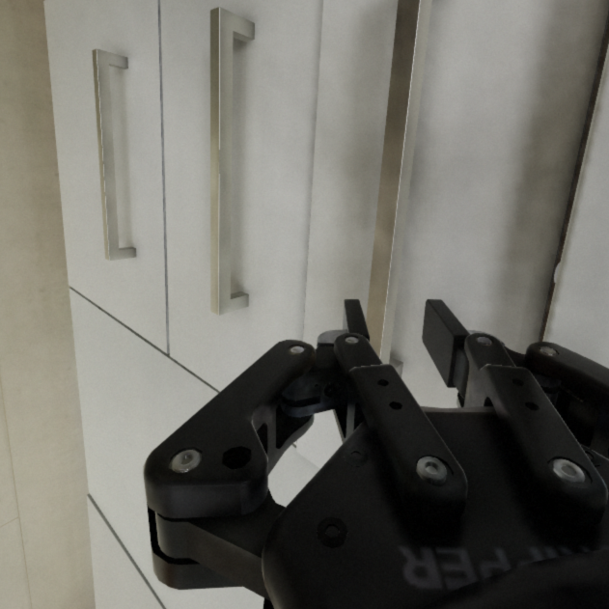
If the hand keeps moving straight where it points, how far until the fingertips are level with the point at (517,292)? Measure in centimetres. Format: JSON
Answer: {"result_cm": 1.6}
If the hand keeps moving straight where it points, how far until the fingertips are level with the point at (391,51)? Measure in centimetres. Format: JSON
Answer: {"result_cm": 7.7}
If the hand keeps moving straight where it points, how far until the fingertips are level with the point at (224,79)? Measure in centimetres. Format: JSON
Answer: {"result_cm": 14.3}
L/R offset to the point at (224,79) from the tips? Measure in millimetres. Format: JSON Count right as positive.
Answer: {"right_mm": -104}
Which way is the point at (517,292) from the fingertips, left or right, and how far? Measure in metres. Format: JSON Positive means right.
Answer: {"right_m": 0.068}
